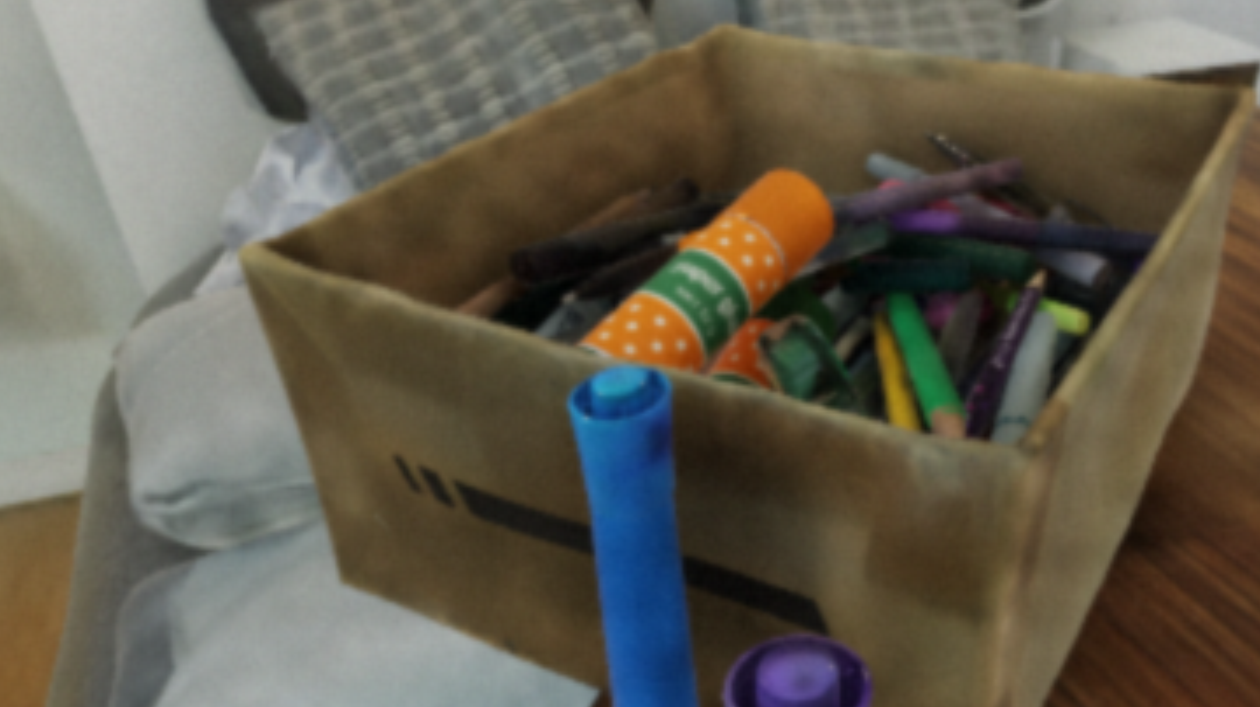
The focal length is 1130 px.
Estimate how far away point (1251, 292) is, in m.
0.485
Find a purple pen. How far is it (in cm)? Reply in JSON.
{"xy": [1142, 243], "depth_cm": 36.6}
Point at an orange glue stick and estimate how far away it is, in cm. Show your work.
Location: (687, 302)
Endpoints: (657, 273), (722, 346)
Size in the image = √((722 − 657)² + (346 − 273)²) = 98 px
Physical size ≈ 2.6 cm
Distance from the camera = focal length × physical size ÷ size in the image = 1130 × 2.6 ÷ 98 = 30.0 cm
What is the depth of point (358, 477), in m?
0.299
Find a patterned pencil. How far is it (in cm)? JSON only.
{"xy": [1027, 299], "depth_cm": 34.1}
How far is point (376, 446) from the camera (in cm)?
28.5
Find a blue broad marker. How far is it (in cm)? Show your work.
Location: (645, 600)
Endpoints: (609, 680), (692, 670)
Size in the image = √((692 − 609)² + (680 − 670)²) = 84 px
Physical size ≈ 1.7 cm
Distance from the camera = focal length × physical size ÷ size in the image = 1130 × 1.7 ÷ 84 = 22.9 cm
